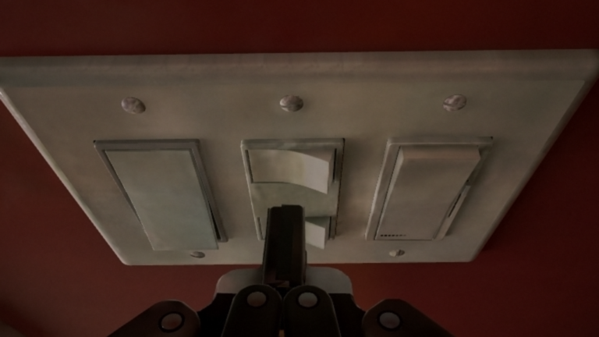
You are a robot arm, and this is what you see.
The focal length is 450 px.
How far does the camera sit from the rocker switch at [161, 188], in cm? 15.9
How far away does the spot at [203, 199] sit from the point where this was shot, in cm? 16.4
Okay, how far behind the switch plate at [505, 121] does the spot at [170, 221] sit, in cm? 3.7
Would you say the spot at [481, 205] is behind the spot at [281, 21], depth-wise, from the camera's view? True or false? true
If I drew a straight line from the rocker switch at [161, 188] to the switch plate at [505, 121], how long would it be, in cm? 11.4
how far the spot at [274, 263] from the spot at [481, 205]
Use cm. 9.5
How far is the spot at [274, 263] from me, looking through this camera, in cm? 12.0
